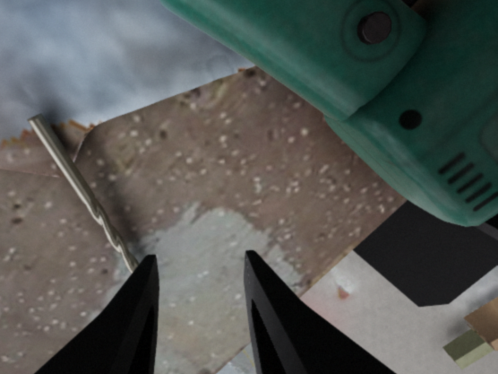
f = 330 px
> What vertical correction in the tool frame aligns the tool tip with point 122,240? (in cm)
2.6 cm down.
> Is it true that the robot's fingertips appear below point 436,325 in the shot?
No.
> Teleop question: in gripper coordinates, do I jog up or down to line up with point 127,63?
Up.
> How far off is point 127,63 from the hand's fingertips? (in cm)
Around 8.6 cm.
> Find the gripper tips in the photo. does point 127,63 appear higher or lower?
Higher.
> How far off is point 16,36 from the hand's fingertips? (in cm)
Around 11.3 cm.
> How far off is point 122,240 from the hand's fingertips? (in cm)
Around 6.4 cm.
